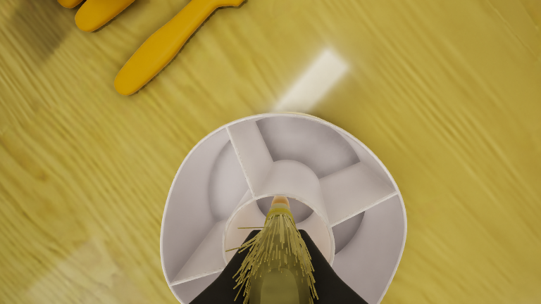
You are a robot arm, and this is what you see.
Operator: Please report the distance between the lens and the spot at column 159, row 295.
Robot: roughly 29.6 cm
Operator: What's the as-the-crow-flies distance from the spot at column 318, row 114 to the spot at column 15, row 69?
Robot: roughly 24.4 cm
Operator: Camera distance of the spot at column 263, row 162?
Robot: roughly 21.9 cm
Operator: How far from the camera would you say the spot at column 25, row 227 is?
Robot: roughly 29.9 cm
